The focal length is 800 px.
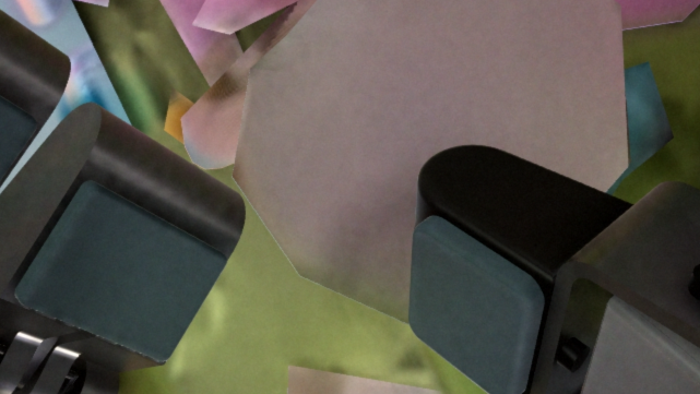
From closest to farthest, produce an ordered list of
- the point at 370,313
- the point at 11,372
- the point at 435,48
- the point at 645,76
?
the point at 11,372
the point at 435,48
the point at 645,76
the point at 370,313

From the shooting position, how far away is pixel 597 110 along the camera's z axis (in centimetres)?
16.5

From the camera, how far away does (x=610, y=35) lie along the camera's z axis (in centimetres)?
15.8

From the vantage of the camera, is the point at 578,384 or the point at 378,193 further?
the point at 378,193

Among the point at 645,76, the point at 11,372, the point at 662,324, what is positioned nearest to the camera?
the point at 662,324

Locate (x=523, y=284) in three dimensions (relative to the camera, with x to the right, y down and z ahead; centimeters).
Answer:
(1.9, 1.0, 9.0)

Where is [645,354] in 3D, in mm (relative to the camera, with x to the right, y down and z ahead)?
(30, 16, 83)

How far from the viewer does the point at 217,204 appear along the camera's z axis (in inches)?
4.13

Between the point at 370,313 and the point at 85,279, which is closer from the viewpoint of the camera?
the point at 85,279

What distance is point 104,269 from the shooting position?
0.094 meters

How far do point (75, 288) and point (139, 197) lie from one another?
0.043ft

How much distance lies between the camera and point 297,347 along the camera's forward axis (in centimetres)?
30.4

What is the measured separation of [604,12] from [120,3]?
18.9cm

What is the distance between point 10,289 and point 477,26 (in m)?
0.107

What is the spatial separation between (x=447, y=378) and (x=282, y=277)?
0.236 ft

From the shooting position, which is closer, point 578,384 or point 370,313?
point 578,384

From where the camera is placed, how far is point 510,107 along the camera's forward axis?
0.544 ft

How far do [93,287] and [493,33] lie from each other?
100mm

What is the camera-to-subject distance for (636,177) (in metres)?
0.276

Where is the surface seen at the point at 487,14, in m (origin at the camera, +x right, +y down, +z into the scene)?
(0.028, -0.037, 0.161)

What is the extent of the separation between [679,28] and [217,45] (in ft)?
0.508

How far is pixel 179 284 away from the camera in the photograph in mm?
100

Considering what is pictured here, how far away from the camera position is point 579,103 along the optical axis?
0.539 feet
